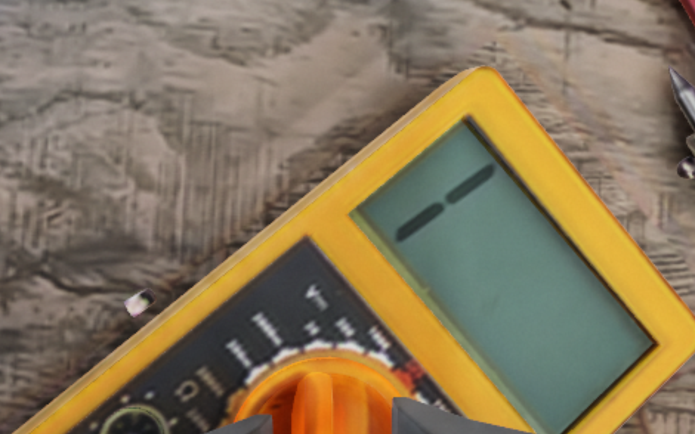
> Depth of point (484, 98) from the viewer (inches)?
5.8 in
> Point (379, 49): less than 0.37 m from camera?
Yes
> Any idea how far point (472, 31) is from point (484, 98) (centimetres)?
3.3 cm
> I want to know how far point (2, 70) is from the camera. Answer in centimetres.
15.5 cm
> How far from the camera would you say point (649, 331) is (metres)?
0.155 m
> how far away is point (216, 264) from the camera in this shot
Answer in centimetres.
16.1 cm
